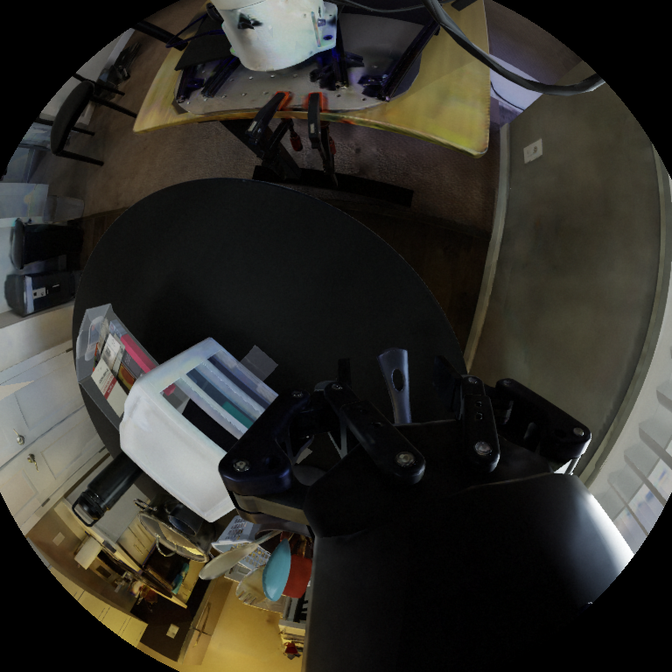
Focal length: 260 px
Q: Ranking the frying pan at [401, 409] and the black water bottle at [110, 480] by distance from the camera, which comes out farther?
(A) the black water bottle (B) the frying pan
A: (A)
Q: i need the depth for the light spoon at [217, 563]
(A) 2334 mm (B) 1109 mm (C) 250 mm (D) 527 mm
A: (C)
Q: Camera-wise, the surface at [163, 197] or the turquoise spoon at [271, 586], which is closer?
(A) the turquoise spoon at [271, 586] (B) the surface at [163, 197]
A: (A)
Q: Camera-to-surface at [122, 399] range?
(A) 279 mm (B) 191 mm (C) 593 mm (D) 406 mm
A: (A)
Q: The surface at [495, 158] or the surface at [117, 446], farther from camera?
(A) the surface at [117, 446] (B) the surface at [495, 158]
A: (B)
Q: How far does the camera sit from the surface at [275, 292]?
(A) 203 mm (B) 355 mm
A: (B)
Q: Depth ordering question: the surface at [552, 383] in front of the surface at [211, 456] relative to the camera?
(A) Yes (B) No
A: (B)
